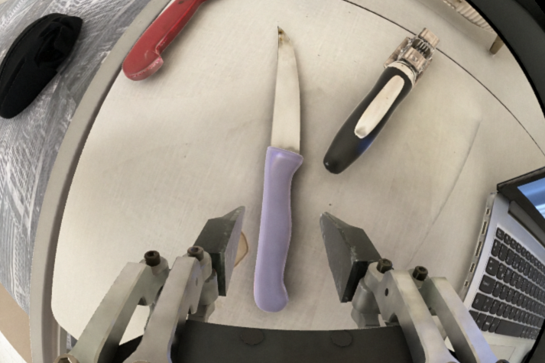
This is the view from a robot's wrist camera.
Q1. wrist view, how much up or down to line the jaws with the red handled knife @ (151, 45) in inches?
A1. 5.0 inches up.

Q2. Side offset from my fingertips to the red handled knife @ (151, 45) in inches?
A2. 4.4 inches to the left.

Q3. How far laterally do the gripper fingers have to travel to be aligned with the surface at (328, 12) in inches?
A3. 1.9 inches to the right.

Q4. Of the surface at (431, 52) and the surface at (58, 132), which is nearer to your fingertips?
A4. The surface at (431, 52).

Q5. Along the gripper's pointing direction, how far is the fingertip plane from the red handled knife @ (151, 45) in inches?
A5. About 2.6 inches.

